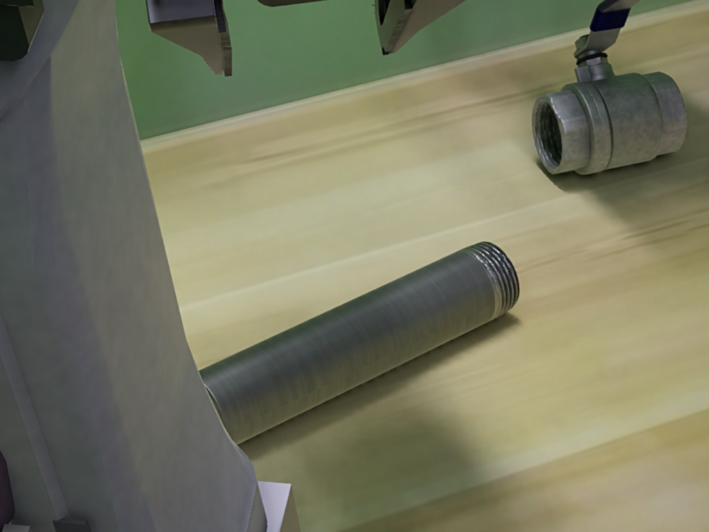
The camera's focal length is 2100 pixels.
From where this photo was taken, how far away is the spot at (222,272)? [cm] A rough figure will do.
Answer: 92 centimeters
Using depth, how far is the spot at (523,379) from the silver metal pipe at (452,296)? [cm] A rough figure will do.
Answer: 4 centimeters
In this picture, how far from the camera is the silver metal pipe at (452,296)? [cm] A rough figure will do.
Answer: 85 centimeters
